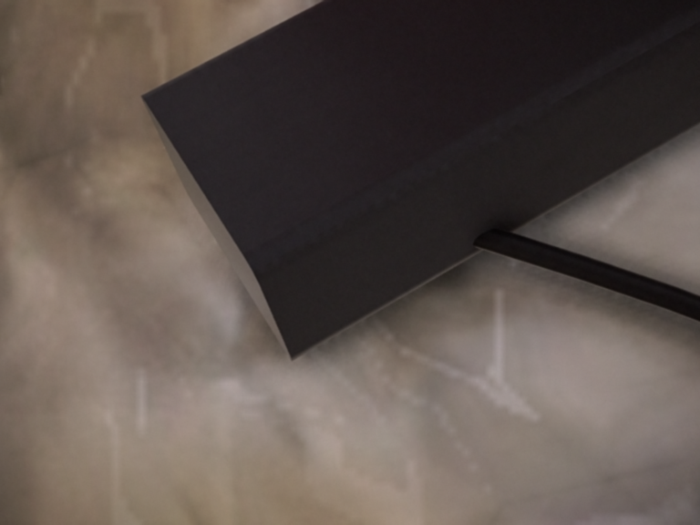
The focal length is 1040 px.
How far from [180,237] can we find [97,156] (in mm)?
27

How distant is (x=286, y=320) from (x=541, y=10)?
6.1 cm

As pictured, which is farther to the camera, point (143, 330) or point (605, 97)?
point (143, 330)

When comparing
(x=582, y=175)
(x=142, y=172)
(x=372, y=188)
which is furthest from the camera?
(x=142, y=172)

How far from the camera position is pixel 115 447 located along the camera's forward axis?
17.4 centimetres

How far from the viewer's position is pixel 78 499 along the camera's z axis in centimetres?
17.7

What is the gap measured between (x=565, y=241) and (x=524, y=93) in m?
0.034

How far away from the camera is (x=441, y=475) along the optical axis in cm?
17.1

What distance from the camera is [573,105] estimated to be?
15.2 centimetres

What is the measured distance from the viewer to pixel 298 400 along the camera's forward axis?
0.573 feet

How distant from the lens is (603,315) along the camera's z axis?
0.171m

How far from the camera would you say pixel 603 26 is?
0.510 feet

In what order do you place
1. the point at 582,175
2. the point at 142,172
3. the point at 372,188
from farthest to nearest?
the point at 142,172
the point at 582,175
the point at 372,188

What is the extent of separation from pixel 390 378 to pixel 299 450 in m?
0.020

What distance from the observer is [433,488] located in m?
0.171

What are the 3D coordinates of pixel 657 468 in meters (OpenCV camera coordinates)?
(0.049, 0.033, 0.166)

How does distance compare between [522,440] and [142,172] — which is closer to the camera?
[522,440]

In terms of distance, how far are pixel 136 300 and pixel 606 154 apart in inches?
3.34

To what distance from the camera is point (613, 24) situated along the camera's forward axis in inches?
6.12

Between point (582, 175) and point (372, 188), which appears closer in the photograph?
point (372, 188)

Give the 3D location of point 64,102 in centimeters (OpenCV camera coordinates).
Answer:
(-6.0, -3.3, 21.7)

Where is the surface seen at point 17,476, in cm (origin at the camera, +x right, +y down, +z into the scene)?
(-5.9, 3.8, 18.3)

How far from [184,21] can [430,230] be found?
8.7cm
